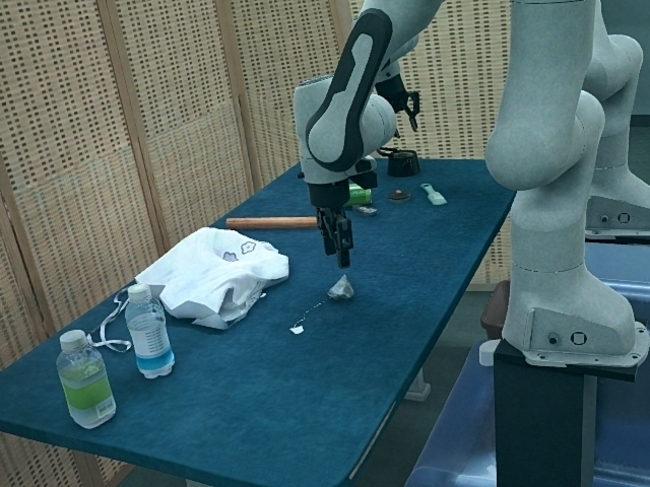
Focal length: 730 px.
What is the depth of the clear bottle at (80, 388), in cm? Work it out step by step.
Real span ≈ 6.5 cm
Endpoints: (65, 393), (108, 381)
Span in pixels = √((108 - 65)² + (393 - 381)²) = 45 px
Distance from the camera = focal length · real span / span in pixels = 730 · 6.5 / 45 = 105.4 cm
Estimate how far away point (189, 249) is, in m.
1.506
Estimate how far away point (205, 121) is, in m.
2.317
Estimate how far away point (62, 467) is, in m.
1.854
